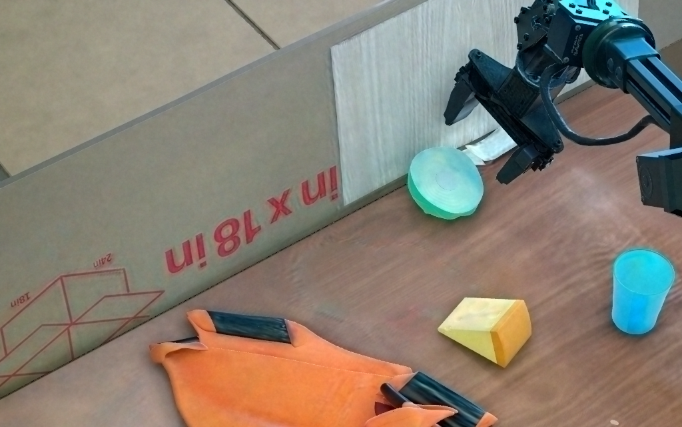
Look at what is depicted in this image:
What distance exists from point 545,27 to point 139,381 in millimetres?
376

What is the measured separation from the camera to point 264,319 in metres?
1.203

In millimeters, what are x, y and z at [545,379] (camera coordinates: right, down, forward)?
(145, 117, 1184)

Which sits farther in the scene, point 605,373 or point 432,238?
point 432,238

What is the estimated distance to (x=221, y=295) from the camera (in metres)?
1.233

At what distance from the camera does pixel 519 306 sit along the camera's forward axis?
1.186 meters

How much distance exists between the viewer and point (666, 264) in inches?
46.88

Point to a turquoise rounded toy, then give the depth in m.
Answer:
(441, 184), 1.269 m

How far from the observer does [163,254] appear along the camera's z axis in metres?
1.198

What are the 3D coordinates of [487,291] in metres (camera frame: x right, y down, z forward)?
(0.109, 0.058, 1.238)

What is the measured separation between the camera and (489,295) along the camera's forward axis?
123.5cm

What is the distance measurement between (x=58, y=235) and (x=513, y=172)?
0.348 metres

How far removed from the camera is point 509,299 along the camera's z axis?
1198 millimetres

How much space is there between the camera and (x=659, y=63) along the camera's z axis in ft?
3.418

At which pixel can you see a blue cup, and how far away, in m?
(640, 275), 1.211 m

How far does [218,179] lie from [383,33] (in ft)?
0.529

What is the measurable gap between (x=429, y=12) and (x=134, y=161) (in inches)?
10.00

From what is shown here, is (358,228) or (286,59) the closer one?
(286,59)

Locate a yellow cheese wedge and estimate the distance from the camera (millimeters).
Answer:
(500, 342), 1173 millimeters

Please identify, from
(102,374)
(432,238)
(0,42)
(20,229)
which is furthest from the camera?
(0,42)
